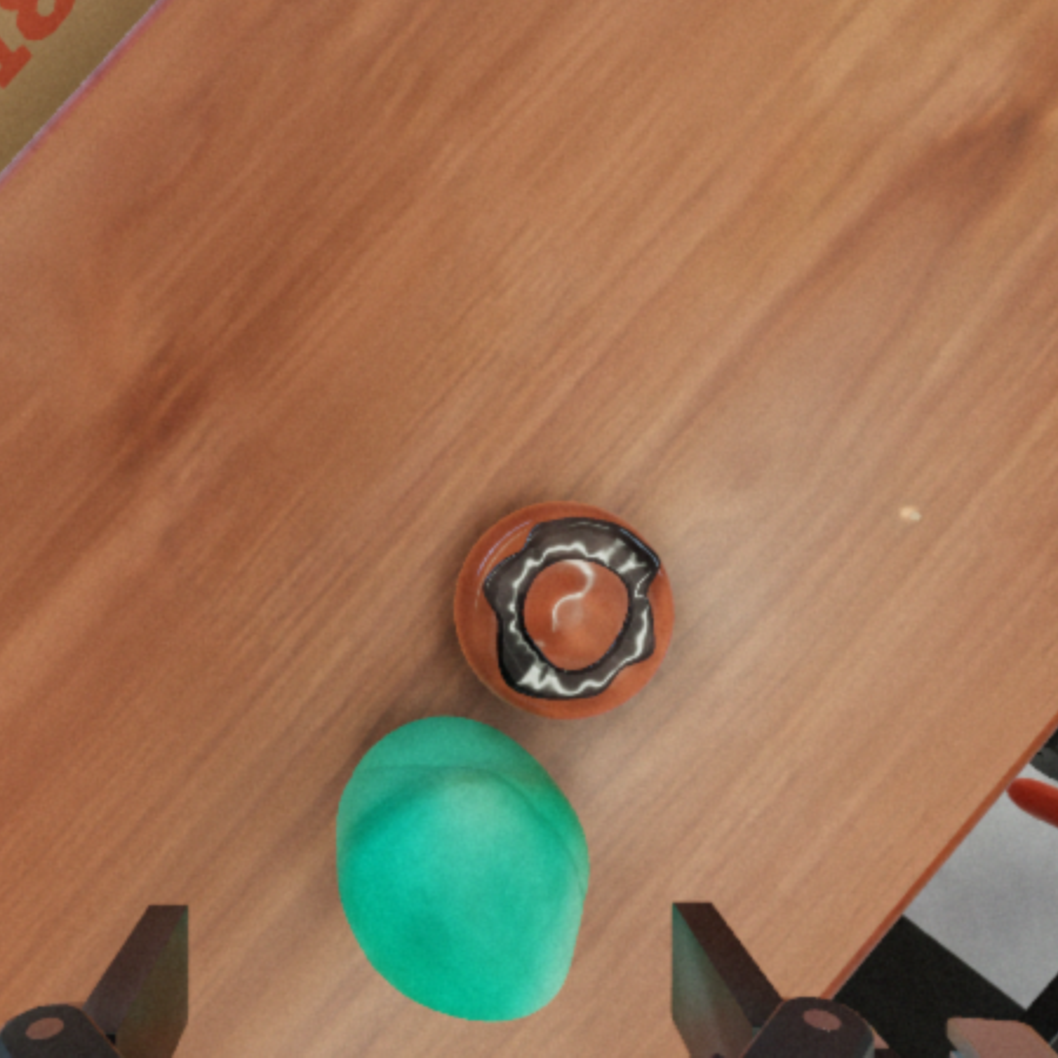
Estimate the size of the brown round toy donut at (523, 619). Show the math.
Actual size ≈ 5.9 cm
Edges: (486, 532), (642, 688)
Apparent size = √((642 − 486)² + (688 − 532)²) = 221 px
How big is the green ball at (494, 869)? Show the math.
Actual size ≈ 6.3 cm
Edges: (336, 869), (590, 869)
Apparent size = 590 − 336 = 254 px
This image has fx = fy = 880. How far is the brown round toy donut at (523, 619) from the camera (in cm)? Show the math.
Depth = focal length × actual size ÷ apparent size = 880 × 5.9 ÷ 221 = 23.5 cm
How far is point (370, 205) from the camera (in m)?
0.260
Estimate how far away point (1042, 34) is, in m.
0.266
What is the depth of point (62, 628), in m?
0.256
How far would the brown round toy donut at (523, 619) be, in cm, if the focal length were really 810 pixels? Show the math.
Depth = focal length × actual size ÷ apparent size = 810 × 5.9 ÷ 221 = 21.6 cm
